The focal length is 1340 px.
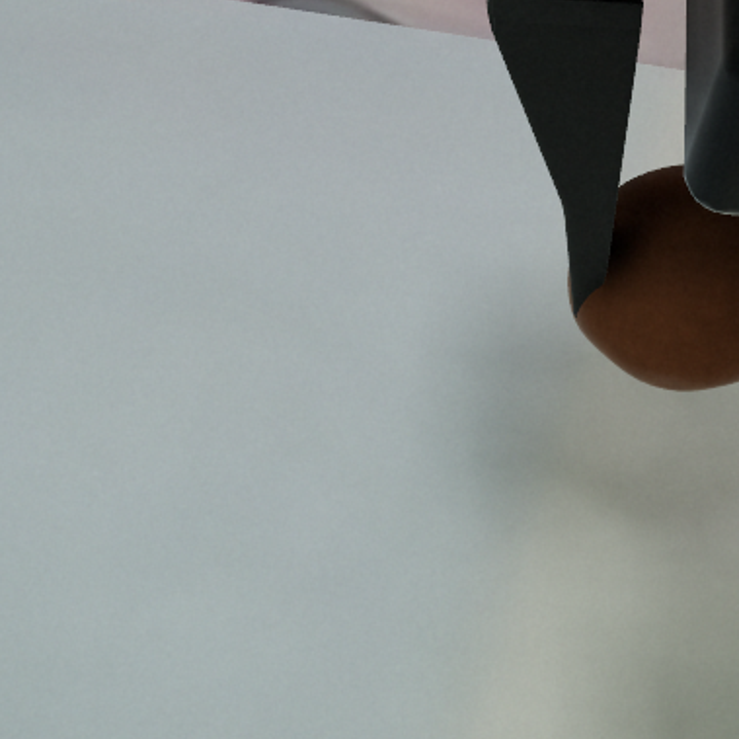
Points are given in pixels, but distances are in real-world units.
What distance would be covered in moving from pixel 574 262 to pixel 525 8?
0.191ft

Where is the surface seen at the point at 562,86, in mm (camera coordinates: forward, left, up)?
(188, -27, 39)

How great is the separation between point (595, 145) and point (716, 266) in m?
0.037

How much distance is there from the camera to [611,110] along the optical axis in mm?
191

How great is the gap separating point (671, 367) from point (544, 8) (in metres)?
0.076

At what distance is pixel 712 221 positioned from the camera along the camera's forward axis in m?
0.223

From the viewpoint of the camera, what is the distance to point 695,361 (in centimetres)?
22.7

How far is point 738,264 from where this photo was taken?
222mm

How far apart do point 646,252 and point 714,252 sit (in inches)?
0.43

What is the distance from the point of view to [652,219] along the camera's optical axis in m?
0.226

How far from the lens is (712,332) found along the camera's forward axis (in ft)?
0.733

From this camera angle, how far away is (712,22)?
10.7 cm

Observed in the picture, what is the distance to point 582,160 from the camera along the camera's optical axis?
0.660ft

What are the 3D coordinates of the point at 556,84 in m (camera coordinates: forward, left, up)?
(0.187, -0.026, 0.040)

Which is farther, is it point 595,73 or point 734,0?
point 595,73

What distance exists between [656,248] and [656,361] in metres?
0.019

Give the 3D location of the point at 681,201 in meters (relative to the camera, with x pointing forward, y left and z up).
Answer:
(0.226, -0.052, 0.028)

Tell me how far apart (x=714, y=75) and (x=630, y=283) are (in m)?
0.123

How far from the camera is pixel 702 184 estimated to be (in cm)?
11.3
